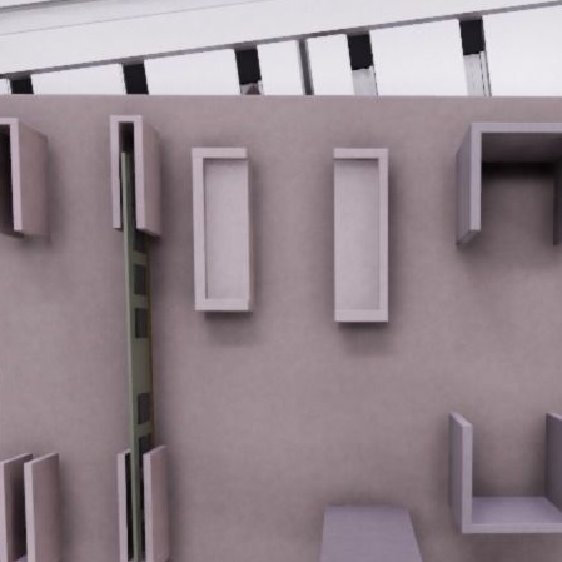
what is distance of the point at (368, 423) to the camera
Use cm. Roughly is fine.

29 cm.

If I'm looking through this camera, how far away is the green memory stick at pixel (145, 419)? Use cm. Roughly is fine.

28 cm.

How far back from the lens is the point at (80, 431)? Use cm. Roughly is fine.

30 cm.

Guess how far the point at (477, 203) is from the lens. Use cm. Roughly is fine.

25 cm.

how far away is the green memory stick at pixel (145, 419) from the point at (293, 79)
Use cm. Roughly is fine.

13 cm.

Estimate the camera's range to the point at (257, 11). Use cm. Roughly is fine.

31 cm.

